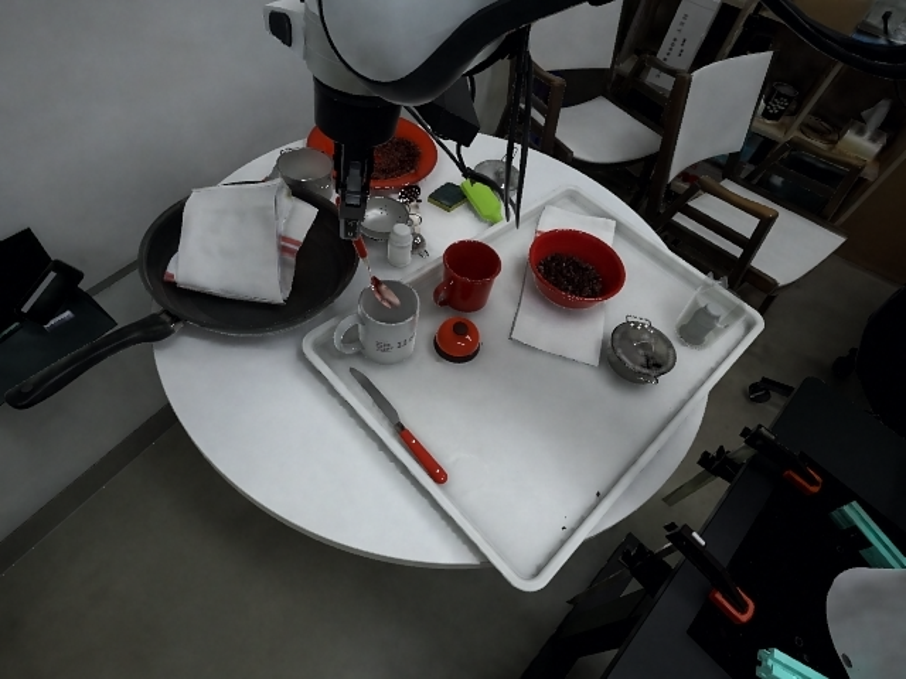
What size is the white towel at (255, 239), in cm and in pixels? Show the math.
Actual span ≈ 17.1 cm
Edge pixels: (182, 218), (296, 252)
Apparent span = √((296 − 182)² + (252 − 218)²) = 119 px
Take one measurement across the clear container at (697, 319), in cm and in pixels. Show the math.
Actual span ≈ 10.7 cm
Edge pixels: (678, 336), (731, 291)
Apparent span = √((731 − 678)² + (336 − 291)²) = 70 px
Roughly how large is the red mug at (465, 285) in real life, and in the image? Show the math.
Actual span ≈ 11.5 cm
Edge pixels: (459, 311), (477, 240)
Apparent span = √((477 − 459)² + (311 − 240)²) = 73 px
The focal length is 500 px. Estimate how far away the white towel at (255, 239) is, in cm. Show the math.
Depth = focal length × actual span ÷ apparent span = 500 × 17.1 ÷ 119 = 71.8 cm
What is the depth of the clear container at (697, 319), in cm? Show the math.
Depth = focal length × actual span ÷ apparent span = 500 × 10.7 ÷ 70 = 76.4 cm
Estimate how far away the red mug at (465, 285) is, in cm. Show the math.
Depth = focal length × actual span ÷ apparent span = 500 × 11.5 ÷ 73 = 78.8 cm
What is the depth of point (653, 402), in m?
0.760
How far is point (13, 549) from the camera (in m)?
1.105
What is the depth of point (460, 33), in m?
0.253
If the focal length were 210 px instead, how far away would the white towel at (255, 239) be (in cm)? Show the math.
Depth = focal length × actual span ÷ apparent span = 210 × 17.1 ÷ 119 = 30.2 cm
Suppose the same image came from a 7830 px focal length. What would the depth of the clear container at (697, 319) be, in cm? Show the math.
Depth = focal length × actual span ÷ apparent span = 7830 × 10.7 ÷ 70 = 1196.9 cm
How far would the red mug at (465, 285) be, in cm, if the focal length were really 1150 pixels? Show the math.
Depth = focal length × actual span ÷ apparent span = 1150 × 11.5 ÷ 73 = 181.2 cm
